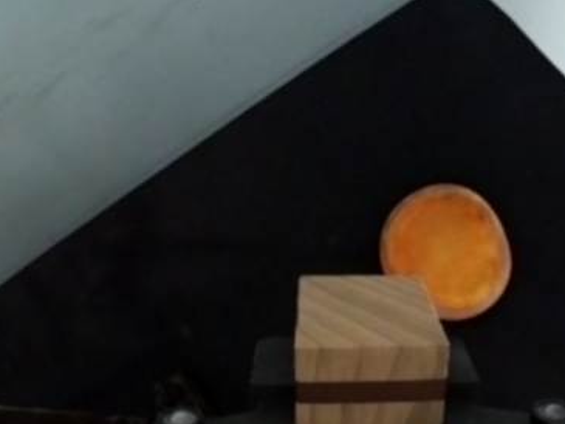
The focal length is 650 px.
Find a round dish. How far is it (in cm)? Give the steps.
Position in the image: (421, 225)
Edge pixels: (396, 205), (501, 292)
Span in pixels = √((501 - 396)² + (292 - 205)²) = 136 px
True span ≈ 10.3 cm
Distance = focal length × true span / span in pixels = 650 × 10.3 / 136 = 49.2 cm
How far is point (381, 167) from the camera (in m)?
0.521
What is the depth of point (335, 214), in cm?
51.4
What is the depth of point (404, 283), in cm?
11.6
